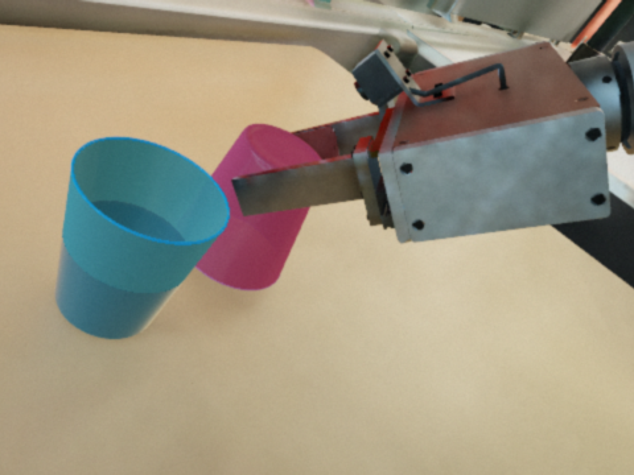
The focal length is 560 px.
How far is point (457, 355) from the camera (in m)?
0.418
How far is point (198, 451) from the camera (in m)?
0.264
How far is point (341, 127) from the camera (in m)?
0.348
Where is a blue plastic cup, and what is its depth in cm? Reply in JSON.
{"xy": [128, 276], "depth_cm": 25.0}
